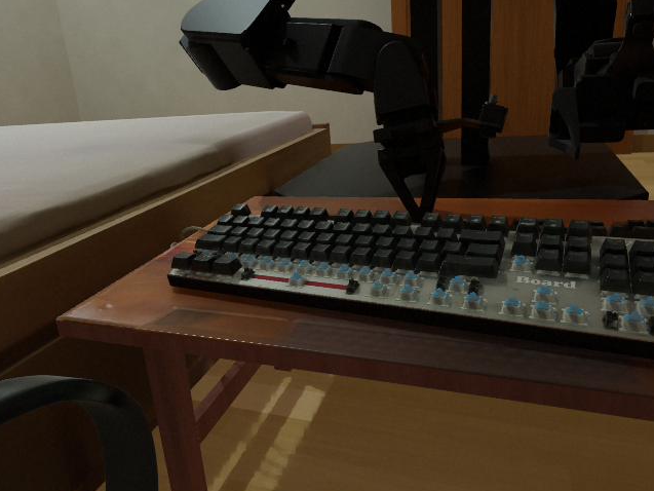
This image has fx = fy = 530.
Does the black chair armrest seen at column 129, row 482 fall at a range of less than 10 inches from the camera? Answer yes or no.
no

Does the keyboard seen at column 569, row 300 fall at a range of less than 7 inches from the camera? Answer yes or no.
no

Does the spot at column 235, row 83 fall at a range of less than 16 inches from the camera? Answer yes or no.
no

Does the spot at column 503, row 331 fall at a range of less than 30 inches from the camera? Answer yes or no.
yes

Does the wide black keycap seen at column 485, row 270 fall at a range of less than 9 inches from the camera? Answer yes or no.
no

